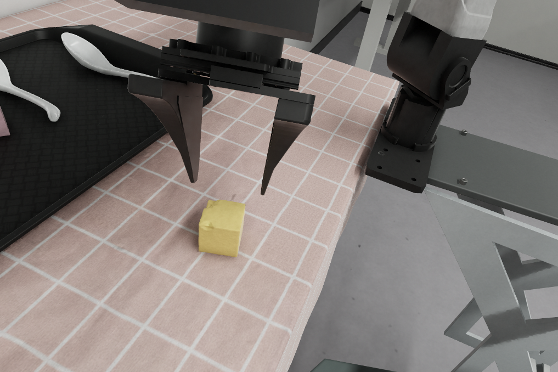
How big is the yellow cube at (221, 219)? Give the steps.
True size ≈ 4.7 cm
Opposite edges: (216, 253), (224, 200)
Size in the image = √((224 − 216)² + (253 − 200)²) = 54 px
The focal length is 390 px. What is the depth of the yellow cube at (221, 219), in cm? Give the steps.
Distance from the camera = focal length × true size / size in the image = 390 × 4.7 / 54 = 33.9 cm
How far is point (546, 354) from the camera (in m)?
0.698
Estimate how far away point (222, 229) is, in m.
0.316
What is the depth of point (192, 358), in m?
0.272
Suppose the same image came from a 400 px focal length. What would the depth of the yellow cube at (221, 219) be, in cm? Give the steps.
Distance from the camera = focal length × true size / size in the image = 400 × 4.7 / 54 = 34.8 cm
